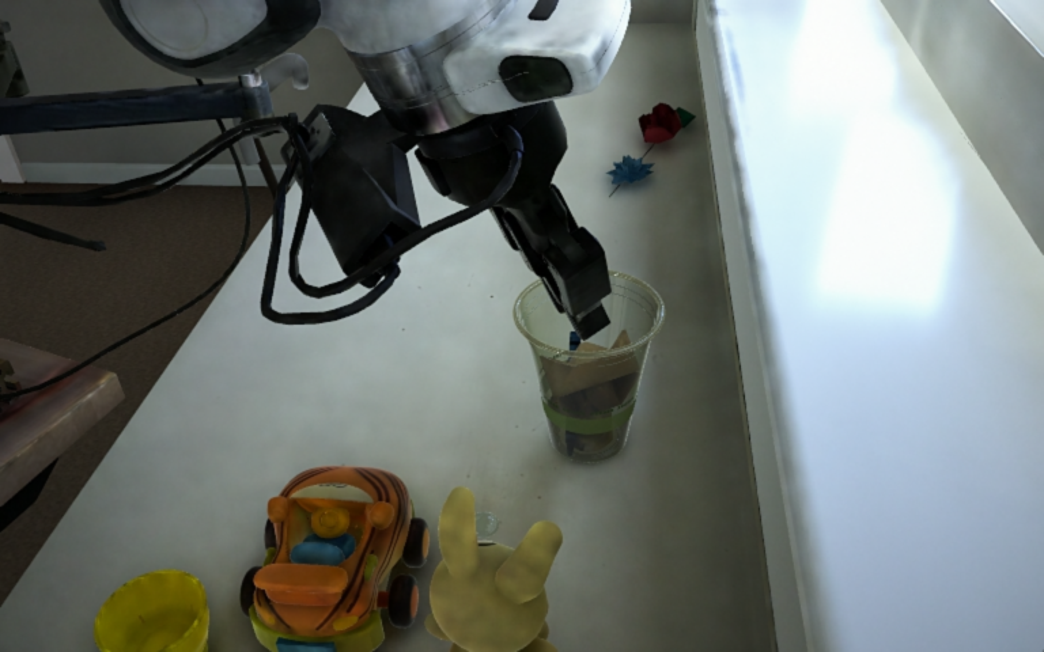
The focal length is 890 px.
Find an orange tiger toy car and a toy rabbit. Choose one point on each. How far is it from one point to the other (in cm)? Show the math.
Orange tiger toy car: pixel (322, 518), depth ≈ 51.3 cm
Toy rabbit: pixel (515, 606), depth ≈ 41.6 cm
Gap in the image plane ≈ 11.4 cm
Depth gap = 51.3 − 41.6 = 9.7 cm
Distance = √(gap in the image plane² + depth gap²) = √(11.4² + 9.7²) = 15.0 cm
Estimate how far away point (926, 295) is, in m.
0.264
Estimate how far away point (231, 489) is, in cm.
60.8
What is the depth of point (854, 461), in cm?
21.1
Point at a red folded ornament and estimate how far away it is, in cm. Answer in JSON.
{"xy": [669, 122], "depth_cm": 100.6}
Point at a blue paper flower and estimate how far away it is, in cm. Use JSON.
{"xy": [636, 171], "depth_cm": 94.4}
